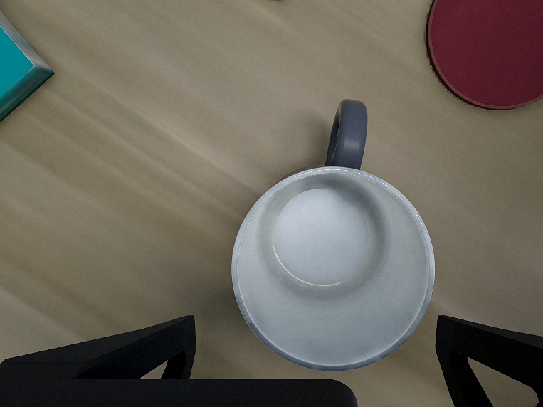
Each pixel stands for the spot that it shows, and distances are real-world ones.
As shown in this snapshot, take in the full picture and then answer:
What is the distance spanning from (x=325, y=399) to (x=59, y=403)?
46 millimetres

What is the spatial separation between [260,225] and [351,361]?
9.5cm

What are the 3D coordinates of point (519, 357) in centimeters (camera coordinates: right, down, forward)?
(6.0, 3.7, 9.9)

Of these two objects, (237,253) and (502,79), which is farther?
(502,79)

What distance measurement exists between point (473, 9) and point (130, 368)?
26.0 cm

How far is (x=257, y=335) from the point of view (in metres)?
0.166

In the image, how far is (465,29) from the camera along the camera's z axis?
245mm

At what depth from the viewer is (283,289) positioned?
240mm

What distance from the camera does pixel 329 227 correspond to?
245 millimetres

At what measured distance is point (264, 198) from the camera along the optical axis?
16.2cm

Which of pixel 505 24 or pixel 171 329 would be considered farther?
pixel 505 24

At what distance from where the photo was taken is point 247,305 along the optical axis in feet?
0.560

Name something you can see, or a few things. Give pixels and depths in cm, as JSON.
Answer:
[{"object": "cup", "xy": [366, 288], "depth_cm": 23.5}]

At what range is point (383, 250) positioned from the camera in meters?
0.238

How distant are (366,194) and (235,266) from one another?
0.341 feet

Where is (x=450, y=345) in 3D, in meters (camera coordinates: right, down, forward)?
(0.060, 0.048, 0.139)

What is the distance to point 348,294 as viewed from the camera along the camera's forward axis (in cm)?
24.2

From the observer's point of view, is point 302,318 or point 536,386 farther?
point 302,318
